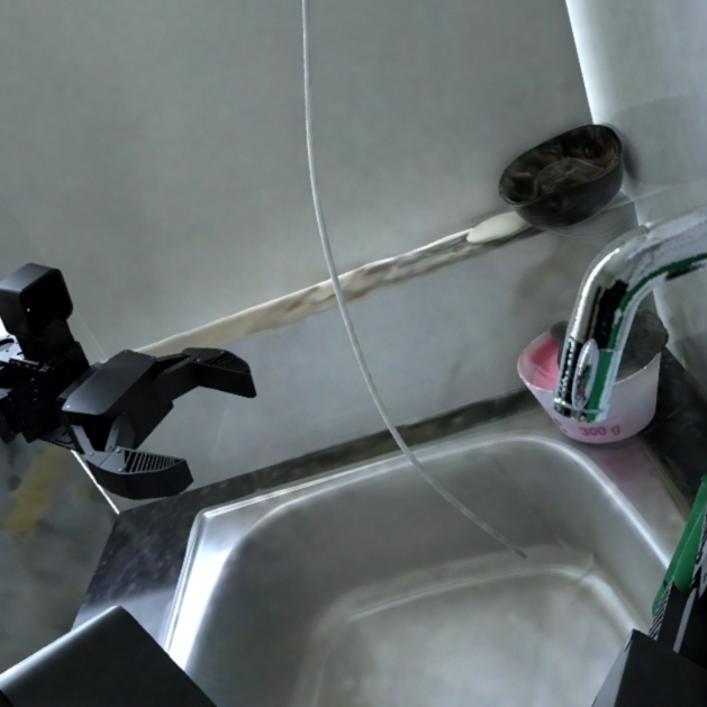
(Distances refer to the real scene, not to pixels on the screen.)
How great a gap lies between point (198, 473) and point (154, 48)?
46.0cm

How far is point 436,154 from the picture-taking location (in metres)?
0.652

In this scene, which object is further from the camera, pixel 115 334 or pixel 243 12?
pixel 115 334

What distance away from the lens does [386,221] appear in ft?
2.257

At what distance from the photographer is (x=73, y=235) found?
2.261 ft

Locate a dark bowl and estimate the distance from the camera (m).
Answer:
[589,156], 0.631 m

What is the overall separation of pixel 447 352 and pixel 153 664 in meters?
0.579

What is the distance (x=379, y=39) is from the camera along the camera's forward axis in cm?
59.4

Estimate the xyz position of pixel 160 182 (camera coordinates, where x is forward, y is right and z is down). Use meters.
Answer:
(0.660, -0.199, -0.176)

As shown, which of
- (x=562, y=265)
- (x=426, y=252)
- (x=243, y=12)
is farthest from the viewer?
(x=426, y=252)

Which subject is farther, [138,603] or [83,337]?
[83,337]

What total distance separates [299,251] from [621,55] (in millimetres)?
353

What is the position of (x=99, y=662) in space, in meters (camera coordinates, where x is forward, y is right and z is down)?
(0.132, -0.049, 0.059)

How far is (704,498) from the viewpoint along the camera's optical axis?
236 millimetres

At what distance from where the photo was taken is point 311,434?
2.451 feet

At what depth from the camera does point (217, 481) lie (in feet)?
2.567

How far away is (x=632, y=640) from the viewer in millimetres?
138

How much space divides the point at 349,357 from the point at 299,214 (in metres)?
0.159
